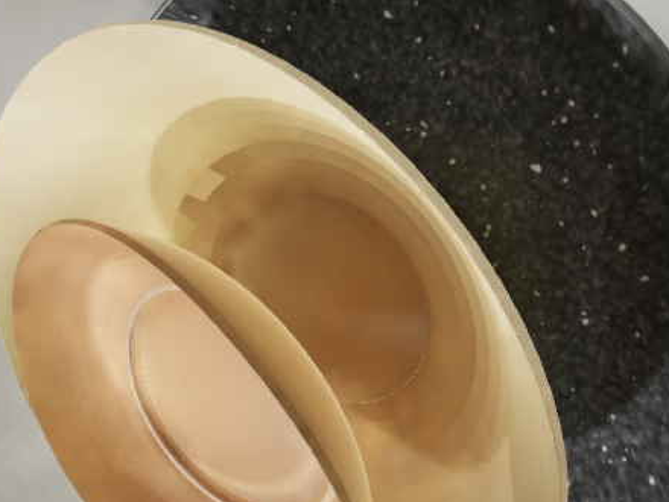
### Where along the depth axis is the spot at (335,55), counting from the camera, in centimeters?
15.8 centimeters.

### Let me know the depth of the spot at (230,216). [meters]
0.169 meters.

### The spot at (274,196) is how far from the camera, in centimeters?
16.1 centimeters.

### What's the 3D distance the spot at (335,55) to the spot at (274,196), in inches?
2.0 inches.

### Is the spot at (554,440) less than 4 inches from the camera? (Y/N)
Y.

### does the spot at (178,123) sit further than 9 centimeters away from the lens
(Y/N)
Y.

